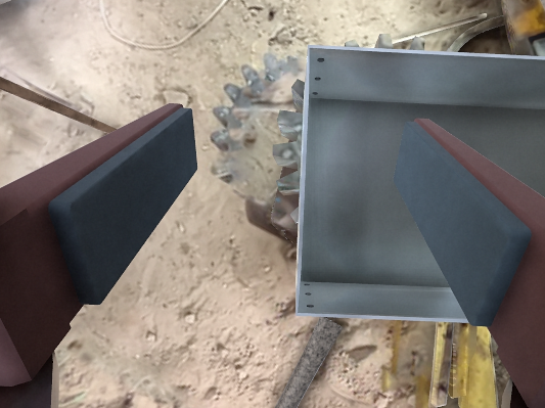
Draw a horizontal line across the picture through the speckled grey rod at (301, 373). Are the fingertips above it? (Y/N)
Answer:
Y.
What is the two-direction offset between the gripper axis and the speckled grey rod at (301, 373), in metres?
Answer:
The gripper should go 0.001 m to the right and 0.249 m down.
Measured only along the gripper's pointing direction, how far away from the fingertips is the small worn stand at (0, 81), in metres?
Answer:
Approximately 0.116 m.
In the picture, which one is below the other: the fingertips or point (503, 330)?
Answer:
Point (503, 330) appears below the fingertips in the picture.
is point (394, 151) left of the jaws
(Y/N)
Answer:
N
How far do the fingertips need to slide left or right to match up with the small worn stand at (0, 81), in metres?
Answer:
From here, 0.190 m to the left.
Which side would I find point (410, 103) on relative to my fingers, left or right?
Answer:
Right!
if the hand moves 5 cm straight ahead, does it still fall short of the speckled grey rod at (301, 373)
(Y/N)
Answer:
Y
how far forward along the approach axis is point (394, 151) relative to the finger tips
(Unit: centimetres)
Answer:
It's 4.7 cm.
